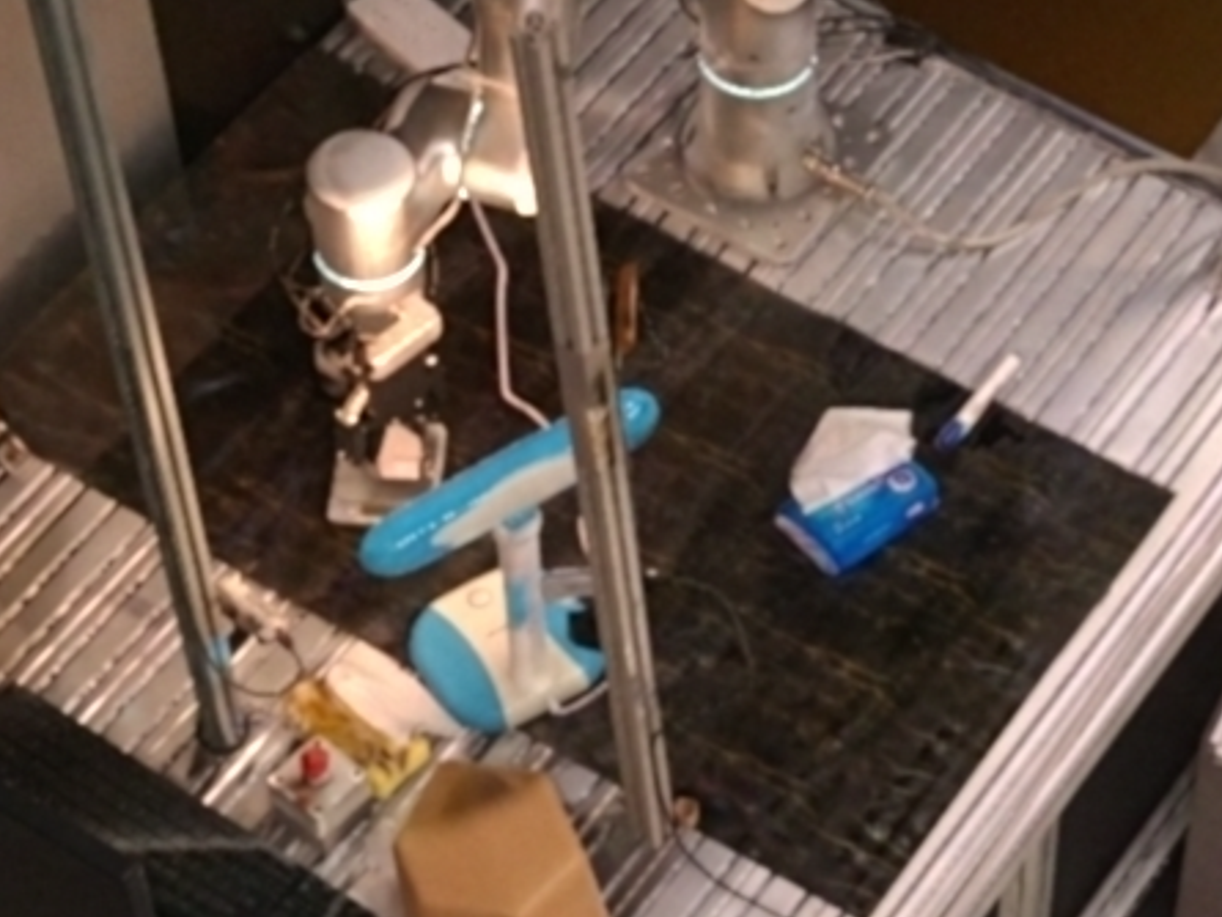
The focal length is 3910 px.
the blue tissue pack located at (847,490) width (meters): 0.16
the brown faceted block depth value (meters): 3.56
